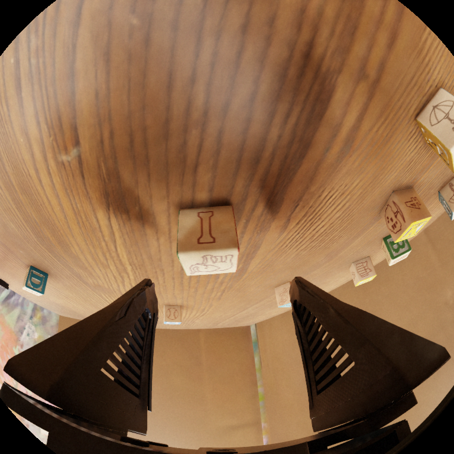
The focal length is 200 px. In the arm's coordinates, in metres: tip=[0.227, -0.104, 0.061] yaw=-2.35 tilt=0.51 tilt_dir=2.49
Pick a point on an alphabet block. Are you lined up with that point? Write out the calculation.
Alphabet block: at (206, 237)
Where the gripper would land: (219, 264)
Error right in the picture ≈ -0.006 m
Error up in the picture ≈ 0.014 m
Picture right, in the arm's axes = (cos(yaw), sin(yaw)) = (cos(-2.35), sin(-2.35)) = (-0.703, -0.711)
Picture up, in the arm's axes = (-sin(yaw), cos(yaw)) = (0.711, -0.703)
Move = error right × picture right + error up × picture up = -0.006 × (-0.703, -0.711) + 0.014 × (0.711, -0.703) = (0.014, -0.006) m
New position = tip + move = (0.227, -0.104) + (0.014, -0.006) = (0.241, -0.110) m
Length of the move = √(0.014² + (-0.006)²) = 0.015 m
Lined up (within 0.02 m)? 0.015 < 0.02, so yes
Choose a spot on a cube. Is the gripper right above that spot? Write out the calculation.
Cube: at (169, 316)
Where the gripper would land: (219, 264)
Error right in the picture ≈ -0.089 m
Error up in the picture ≈ -0.227 m
Picture right, in the arm's axes = (cos(yaw), sin(yaw)) = (cos(-2.35), sin(-2.35)) = (-0.703, -0.711)
Picture up, in the arm's axes = (-sin(yaw), cos(yaw)) = (0.711, -0.703)
Move = error right × picture right + error up × picture up = -0.089 × (-0.703, -0.711) + (-0.227) × (0.711, -0.703) = (-0.099, 0.223) m
New position = tip + move = (0.227, -0.104) + (-0.099, 0.223) = (0.128, 0.119) m
Length of the move = √((-0.099)² + 0.223²) = 0.244 m
Lined up (within 0.02 m)? 0.244 ≥ 0.02, so no
